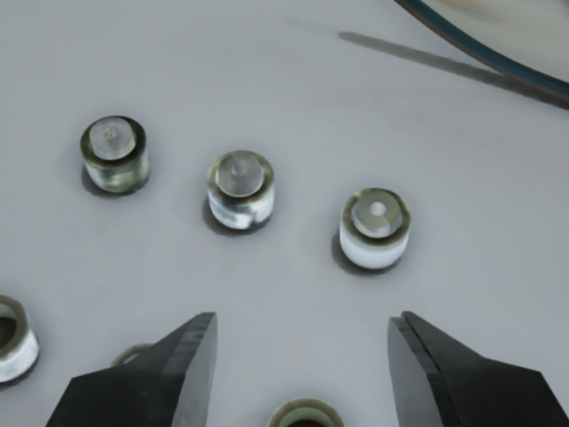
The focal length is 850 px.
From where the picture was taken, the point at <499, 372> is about 92 mm away.
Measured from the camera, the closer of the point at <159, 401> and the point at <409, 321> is the point at <159, 401>.
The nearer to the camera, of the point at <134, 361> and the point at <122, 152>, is the point at <134, 361>.
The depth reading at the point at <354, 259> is 183 mm.
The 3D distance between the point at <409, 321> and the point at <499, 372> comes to 26 mm.
